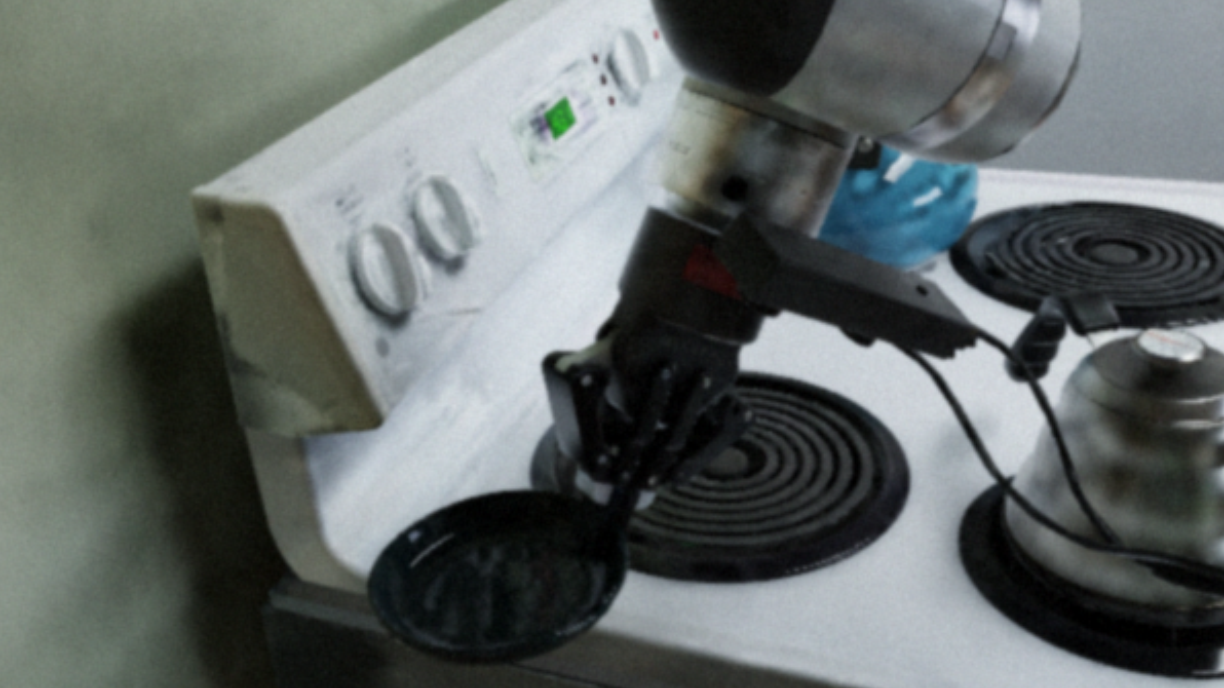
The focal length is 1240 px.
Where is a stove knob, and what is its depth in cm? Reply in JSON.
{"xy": [395, 278], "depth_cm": 69.1}
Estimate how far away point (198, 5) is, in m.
0.759
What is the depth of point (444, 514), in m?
0.668
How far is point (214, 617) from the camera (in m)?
0.861
